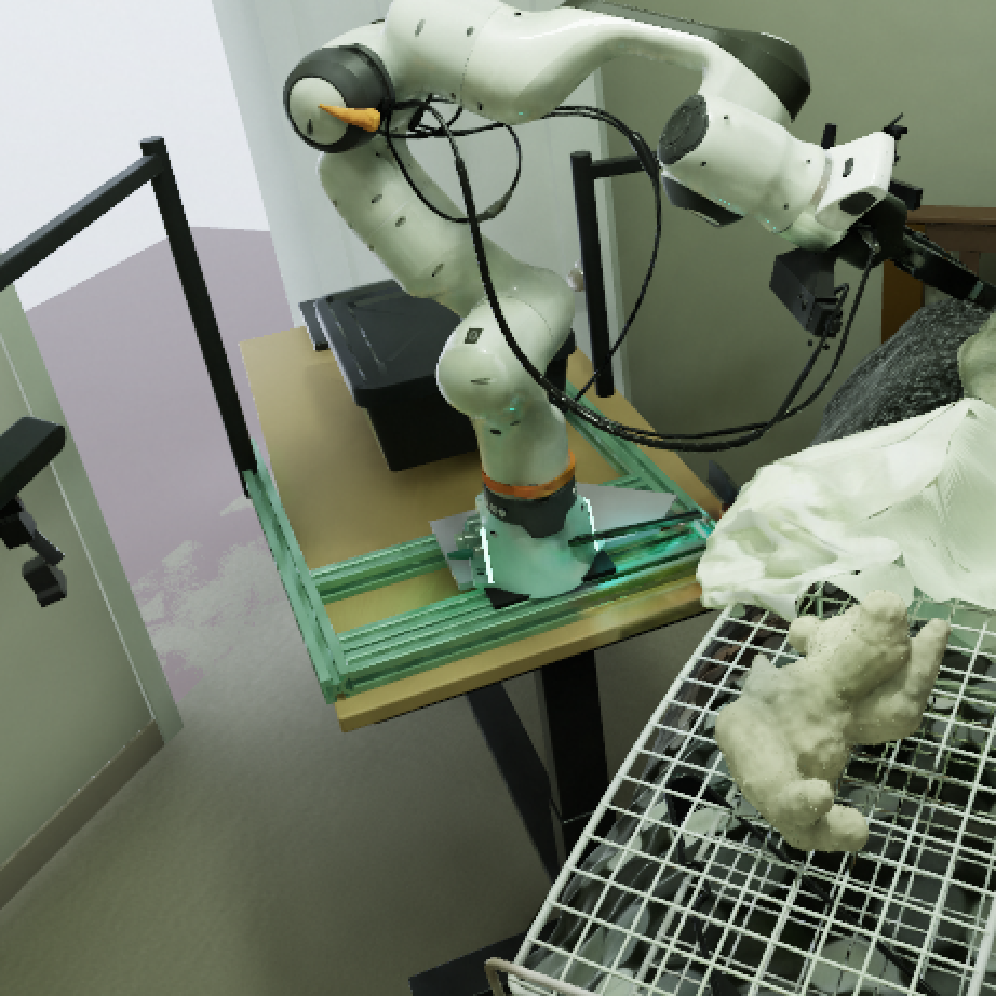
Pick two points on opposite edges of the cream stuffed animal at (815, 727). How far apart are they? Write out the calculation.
Physical size ~ 15.9 cm
Endpoints: (772, 825), (879, 587)
Apparent size = sqrt((879 - 772)**2 + (825 - 587)**2) = 261 px
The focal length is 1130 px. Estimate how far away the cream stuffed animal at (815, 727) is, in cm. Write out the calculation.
Distance = focal length * physical size / apparent size = 1130 * 15.9 / 261 = 68.8 cm
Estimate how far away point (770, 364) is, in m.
2.669
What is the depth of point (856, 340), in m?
2.538
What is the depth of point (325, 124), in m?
1.143
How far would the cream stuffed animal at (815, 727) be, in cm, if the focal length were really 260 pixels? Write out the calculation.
Distance = focal length * physical size / apparent size = 260 * 15.9 / 261 = 15.8 cm
